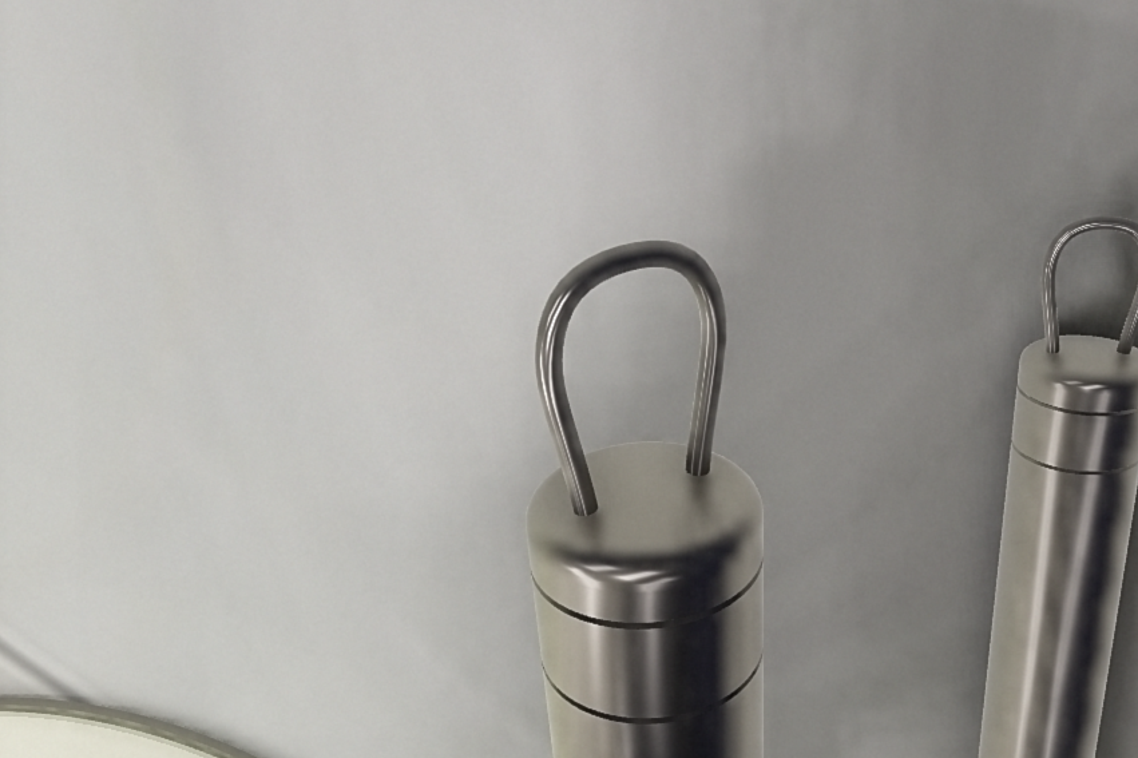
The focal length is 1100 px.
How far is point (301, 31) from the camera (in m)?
0.13
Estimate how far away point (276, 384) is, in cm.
15.1
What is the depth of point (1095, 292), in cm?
13.5
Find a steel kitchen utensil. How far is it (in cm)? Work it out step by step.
Position in the image: (670, 683)
Opposite edges: (532, 578), (763, 578)
Span in the image = 763 - 532 = 231 px
Actual span ~ 1.4 cm
Distance = focal length * actual span / span in the image = 1100 * 1.4 / 231 = 6.7 cm
